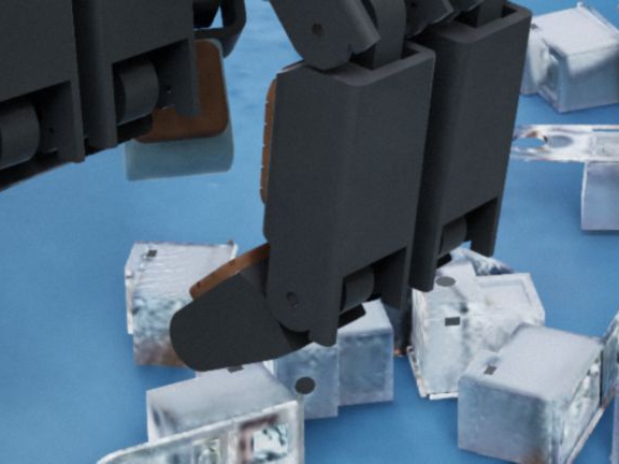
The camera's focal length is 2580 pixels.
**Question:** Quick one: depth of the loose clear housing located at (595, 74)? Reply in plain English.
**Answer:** The camera is 63.4 centimetres from the loose clear housing located at (595, 74).

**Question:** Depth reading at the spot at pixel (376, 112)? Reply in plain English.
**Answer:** The camera is 39.7 centimetres from the spot at pixel (376, 112).

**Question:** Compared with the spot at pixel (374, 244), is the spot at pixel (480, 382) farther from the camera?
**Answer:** Yes.

